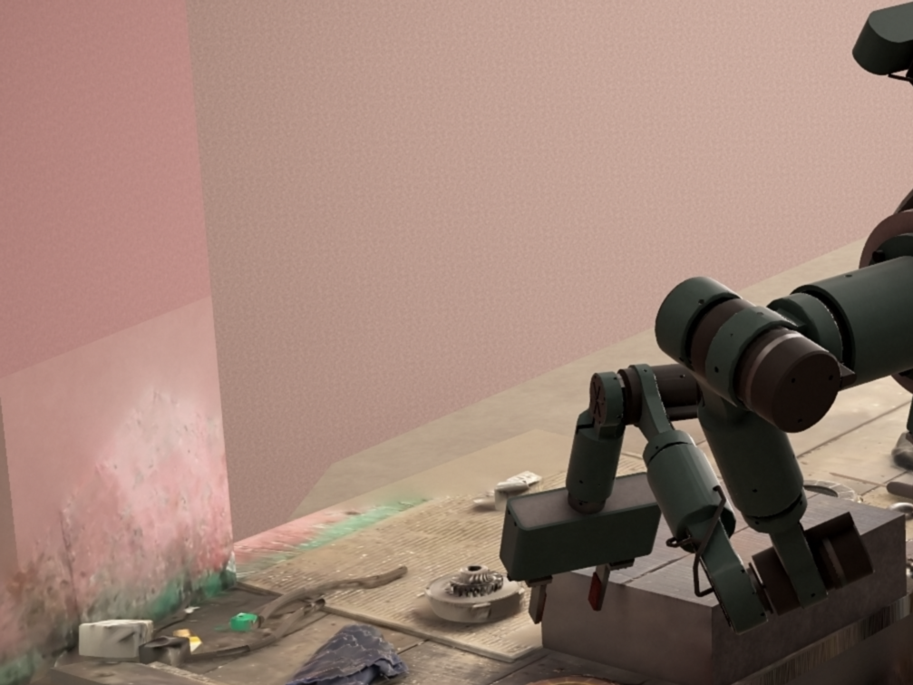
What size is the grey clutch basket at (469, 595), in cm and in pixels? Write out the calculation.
Actual size ~ 10.7 cm
Edge pixels: (424, 593), (524, 593)
Apparent size = 524 - 424 = 100 px
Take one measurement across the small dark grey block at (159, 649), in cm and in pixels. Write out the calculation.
Actual size ~ 5.6 cm
Edge pixels: (138, 648), (191, 653)
Apparent size = sqrt((191 - 138)**2 + (653 - 648)**2) = 53 px
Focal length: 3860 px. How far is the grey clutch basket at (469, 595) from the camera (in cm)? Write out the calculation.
Distance = focal length * actual size / apparent size = 3860 * 10.7 / 100 = 413.0 cm
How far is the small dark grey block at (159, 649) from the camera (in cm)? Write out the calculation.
Distance = focal length * actual size / apparent size = 3860 * 5.6 / 53 = 407.8 cm
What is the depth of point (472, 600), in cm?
407.2
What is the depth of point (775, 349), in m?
3.113
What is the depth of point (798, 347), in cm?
311.0
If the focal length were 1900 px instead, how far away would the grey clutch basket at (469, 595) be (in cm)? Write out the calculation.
Distance = focal length * actual size / apparent size = 1900 * 10.7 / 100 = 203.3 cm
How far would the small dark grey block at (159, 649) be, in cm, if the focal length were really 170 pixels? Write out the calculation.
Distance = focal length * actual size / apparent size = 170 * 5.6 / 53 = 18.0 cm
